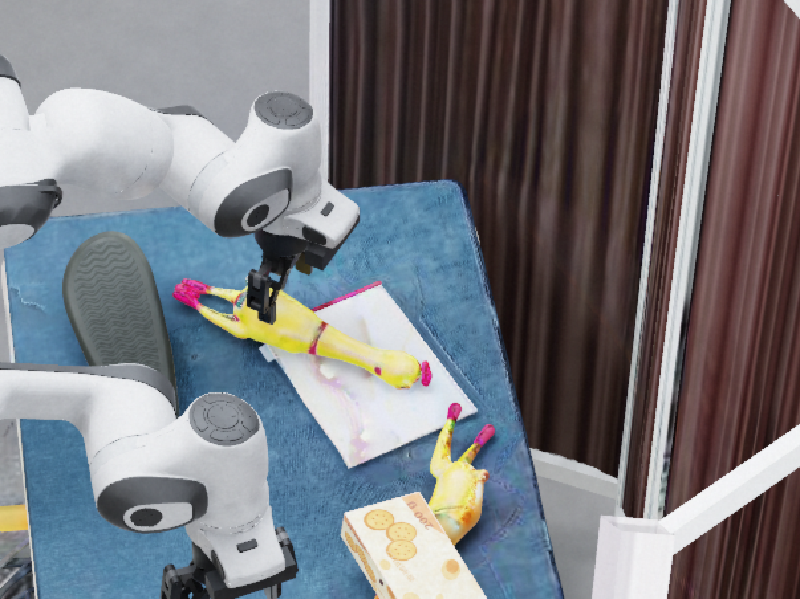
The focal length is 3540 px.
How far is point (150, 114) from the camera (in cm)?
388.1
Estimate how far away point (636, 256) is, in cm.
469.0
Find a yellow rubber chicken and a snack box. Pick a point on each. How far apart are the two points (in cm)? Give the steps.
Yellow rubber chicken: at (289, 324), depth ≈ 436.7 cm
Snack box: at (406, 567), depth ≈ 408.7 cm
Offset in the image plane ≈ 31.7 cm
Depth offset = 436.7 − 408.7 = 28.0 cm
Distance = √(offset in the image plane² + depth offset²) = √(31.7² + 28.0²) = 42.3 cm
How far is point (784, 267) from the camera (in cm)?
370.1
